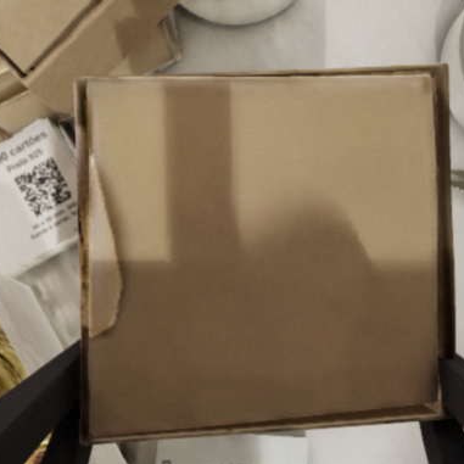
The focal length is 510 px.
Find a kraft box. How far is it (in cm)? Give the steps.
Pixel: (199, 195)
Opposite edges: (79, 261), (452, 246)
Size in the image = √((452 - 79)² + (261 - 246)²) = 373 px
Real size ≈ 8.1 cm
Depth = focal length × real size / size in the image = 510 × 8.1 / 373 = 11.1 cm
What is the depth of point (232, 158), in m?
0.11
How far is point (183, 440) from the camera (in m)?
0.23
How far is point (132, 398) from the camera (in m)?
0.11
